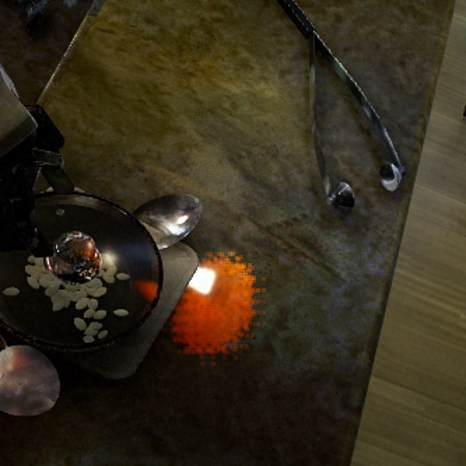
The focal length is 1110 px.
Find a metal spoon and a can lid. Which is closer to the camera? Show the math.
Metal spoon: at (164, 217), depth ≈ 133.0 cm
Can lid: at (37, 381), depth ≈ 110.2 cm
Depths: 110.2 < 133.0
Closer: can lid
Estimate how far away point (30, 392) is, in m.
1.092
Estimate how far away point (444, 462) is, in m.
2.562
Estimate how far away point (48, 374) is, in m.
1.108
